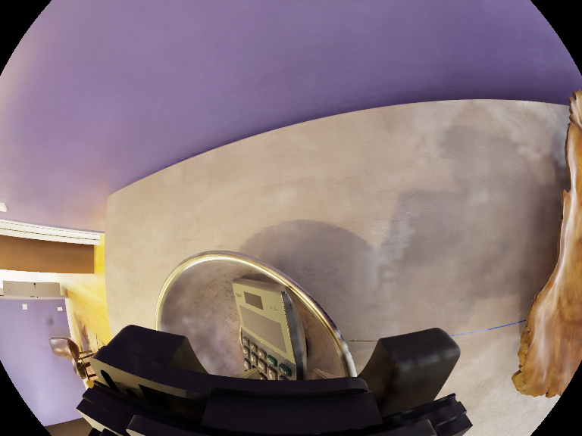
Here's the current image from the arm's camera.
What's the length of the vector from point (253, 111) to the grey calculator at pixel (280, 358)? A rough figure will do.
24 cm.
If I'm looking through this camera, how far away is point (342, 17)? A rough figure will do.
11 cm.
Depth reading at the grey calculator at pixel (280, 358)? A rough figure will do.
13 cm.
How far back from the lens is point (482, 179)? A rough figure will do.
15 cm.
